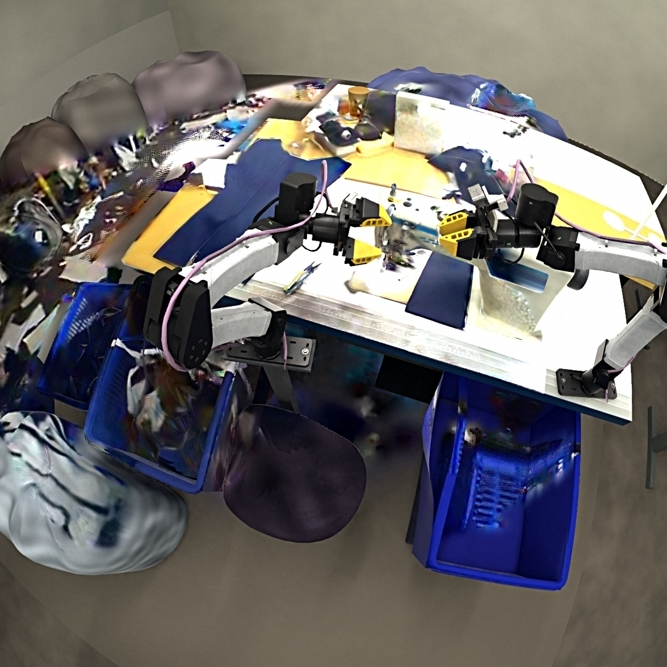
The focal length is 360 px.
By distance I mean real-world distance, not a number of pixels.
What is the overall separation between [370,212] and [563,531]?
1.001 meters

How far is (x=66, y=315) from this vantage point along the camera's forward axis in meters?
1.329

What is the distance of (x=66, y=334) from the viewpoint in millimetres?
1333

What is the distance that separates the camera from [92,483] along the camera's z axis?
0.911m

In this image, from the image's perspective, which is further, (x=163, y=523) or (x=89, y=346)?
(x=89, y=346)

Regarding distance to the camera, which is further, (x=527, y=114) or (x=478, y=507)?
(x=527, y=114)

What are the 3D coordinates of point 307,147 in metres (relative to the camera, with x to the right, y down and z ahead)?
(-0.096, -0.717, 1.269)

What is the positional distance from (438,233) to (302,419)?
654 millimetres

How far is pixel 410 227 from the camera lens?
0.742m

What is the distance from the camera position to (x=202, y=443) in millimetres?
1032

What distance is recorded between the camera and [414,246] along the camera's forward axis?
31.01 inches

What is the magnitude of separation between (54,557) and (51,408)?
94.2 cm

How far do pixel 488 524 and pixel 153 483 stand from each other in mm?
1234

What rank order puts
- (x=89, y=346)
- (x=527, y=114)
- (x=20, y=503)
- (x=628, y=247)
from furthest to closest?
(x=527, y=114) → (x=89, y=346) → (x=20, y=503) → (x=628, y=247)

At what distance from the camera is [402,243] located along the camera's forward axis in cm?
79.6

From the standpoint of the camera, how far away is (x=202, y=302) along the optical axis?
1.486 ft

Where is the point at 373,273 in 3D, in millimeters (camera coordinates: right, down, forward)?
(105, -159, 947)
